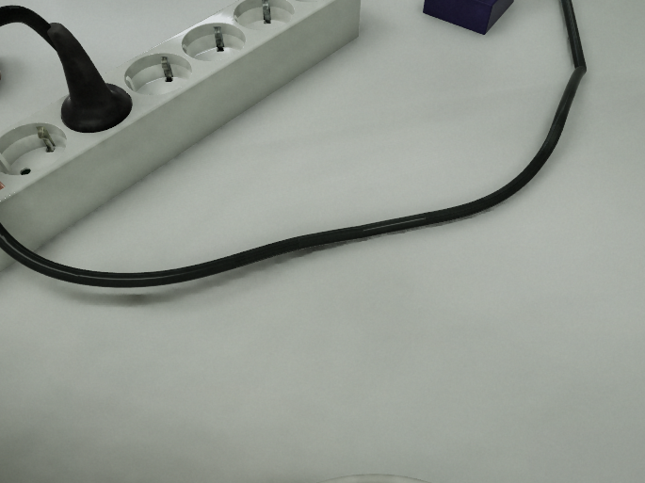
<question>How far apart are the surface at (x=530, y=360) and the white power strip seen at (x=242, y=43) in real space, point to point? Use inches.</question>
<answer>10.0</answer>
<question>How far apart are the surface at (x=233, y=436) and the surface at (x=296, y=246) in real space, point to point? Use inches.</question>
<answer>3.9</answer>
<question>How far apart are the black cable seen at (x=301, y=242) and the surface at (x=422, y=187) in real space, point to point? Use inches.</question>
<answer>3.3</answer>
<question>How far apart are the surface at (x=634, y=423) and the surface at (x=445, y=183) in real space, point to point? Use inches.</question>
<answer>6.2</answer>
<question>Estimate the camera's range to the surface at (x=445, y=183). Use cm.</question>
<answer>32.6</answer>
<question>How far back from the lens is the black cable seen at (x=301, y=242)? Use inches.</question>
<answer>11.2</answer>
